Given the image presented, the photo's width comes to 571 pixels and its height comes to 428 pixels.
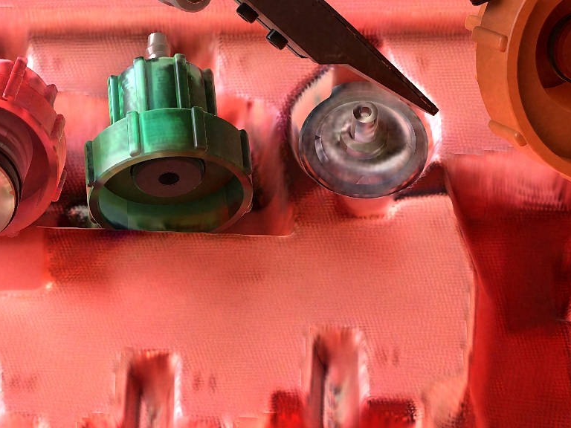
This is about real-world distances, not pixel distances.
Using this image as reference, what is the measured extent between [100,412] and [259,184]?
0.350 ft

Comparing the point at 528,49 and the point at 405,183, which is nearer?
the point at 528,49

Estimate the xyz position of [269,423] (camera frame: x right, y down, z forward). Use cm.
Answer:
(-0.5, 6.4, 78.8)

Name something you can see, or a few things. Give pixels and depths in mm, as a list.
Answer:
- green adapter cap [204,158]: 795 mm
- red adapter cap [13,179]: 780 mm

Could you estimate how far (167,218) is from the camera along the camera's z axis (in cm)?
83.5

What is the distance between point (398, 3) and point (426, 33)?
14 millimetres

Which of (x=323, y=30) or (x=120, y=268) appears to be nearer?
(x=323, y=30)

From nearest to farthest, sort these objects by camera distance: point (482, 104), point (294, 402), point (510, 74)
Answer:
1. point (510, 74)
2. point (294, 402)
3. point (482, 104)

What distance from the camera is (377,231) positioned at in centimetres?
81.7

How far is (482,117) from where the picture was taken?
838mm

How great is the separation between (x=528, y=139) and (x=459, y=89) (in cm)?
23.9

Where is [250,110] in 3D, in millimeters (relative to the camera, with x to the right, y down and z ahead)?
(-12, -34, 843)

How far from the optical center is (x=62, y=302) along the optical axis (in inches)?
31.67

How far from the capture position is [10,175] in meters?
0.780

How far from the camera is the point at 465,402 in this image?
801 mm

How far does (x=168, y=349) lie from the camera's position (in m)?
0.796

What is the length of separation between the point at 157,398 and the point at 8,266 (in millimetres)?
63

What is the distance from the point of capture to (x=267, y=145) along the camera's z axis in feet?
2.779
